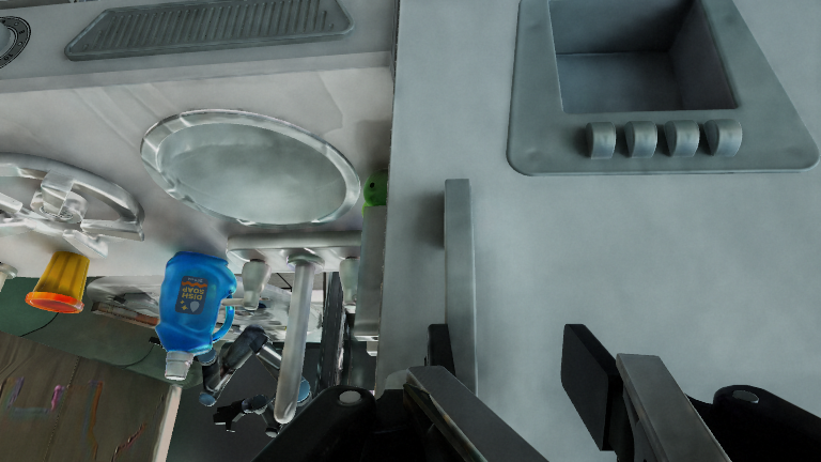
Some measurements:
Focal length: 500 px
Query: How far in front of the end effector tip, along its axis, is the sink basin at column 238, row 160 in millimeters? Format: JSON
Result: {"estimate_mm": 298}
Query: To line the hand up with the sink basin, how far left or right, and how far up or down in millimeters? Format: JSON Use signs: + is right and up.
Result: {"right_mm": -189, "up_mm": 40}
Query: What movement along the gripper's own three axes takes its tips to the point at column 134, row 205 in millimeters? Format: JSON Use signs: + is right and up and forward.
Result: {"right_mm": -271, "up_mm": 4, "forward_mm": 266}
